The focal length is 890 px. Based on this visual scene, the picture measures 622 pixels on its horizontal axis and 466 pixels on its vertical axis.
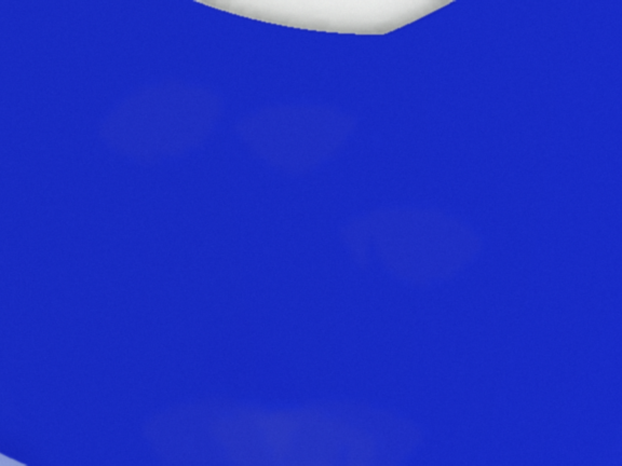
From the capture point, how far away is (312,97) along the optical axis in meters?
0.02

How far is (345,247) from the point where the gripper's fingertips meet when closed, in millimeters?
58

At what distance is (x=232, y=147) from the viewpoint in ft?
0.06

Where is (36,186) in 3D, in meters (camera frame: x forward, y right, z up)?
(0.022, -0.007, 0.001)

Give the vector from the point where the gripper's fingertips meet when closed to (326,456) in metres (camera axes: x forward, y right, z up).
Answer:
(-0.052, 0.001, -0.001)

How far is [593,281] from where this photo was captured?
0.02m

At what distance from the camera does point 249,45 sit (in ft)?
0.06

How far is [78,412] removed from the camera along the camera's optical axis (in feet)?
0.09

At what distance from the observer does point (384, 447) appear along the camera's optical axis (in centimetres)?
2.7

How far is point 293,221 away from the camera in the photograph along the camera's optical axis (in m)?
0.02

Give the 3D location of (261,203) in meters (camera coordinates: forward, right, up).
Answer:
(0.021, -0.001, 0.001)

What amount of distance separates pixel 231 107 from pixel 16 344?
0.041 feet

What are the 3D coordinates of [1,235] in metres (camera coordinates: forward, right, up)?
(0.023, -0.008, 0.000)

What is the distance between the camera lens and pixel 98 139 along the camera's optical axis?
2.0cm

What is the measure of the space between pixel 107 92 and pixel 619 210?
0.50 inches

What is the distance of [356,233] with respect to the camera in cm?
2.1
